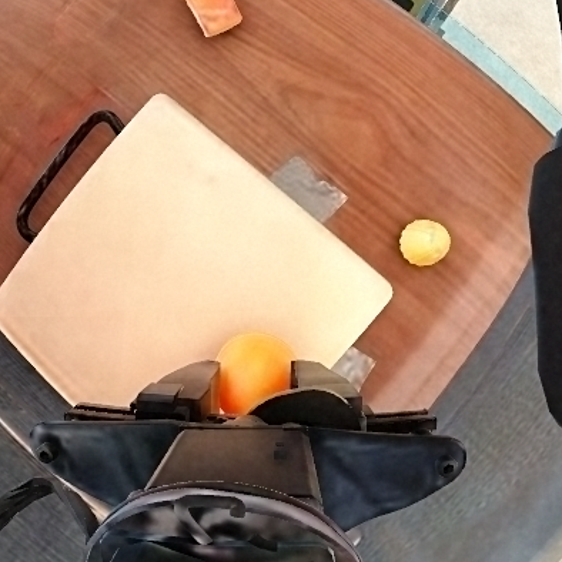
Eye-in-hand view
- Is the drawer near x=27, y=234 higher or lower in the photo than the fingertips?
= higher
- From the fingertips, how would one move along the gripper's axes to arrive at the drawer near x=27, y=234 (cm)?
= left 14.8, up 6.4, forward 9.3
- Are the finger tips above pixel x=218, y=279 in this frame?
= no
